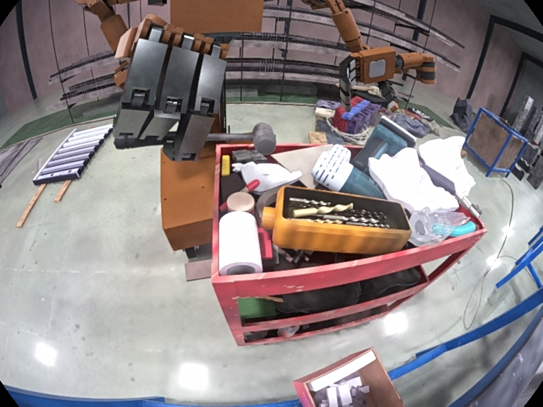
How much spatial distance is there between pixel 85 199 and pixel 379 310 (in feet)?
6.43

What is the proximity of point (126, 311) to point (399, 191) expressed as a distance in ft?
3.73

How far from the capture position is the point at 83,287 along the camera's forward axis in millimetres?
824

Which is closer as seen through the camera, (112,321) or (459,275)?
(112,321)

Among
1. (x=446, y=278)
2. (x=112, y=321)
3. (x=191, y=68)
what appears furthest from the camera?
(x=446, y=278)

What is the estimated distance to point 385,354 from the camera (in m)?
0.76

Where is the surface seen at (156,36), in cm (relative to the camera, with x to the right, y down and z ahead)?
(-11.0, -16.0, 15.1)

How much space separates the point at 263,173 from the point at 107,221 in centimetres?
122.8

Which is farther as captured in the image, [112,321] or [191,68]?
[112,321]

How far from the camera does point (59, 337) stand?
1.960ft

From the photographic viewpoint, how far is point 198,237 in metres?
0.88

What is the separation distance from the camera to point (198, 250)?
1.09 m

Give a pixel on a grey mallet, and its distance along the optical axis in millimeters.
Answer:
[263,135], 288 millimeters

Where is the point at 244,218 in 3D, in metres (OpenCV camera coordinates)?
(-0.039, 0.022, 0.317)

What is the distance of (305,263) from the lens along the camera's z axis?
1.249ft

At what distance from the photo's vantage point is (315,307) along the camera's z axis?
52.6 centimetres

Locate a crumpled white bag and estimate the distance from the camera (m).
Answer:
[416,193], 0.366 m

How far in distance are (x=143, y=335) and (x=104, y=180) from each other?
1241 mm

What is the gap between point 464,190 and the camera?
1.388 ft
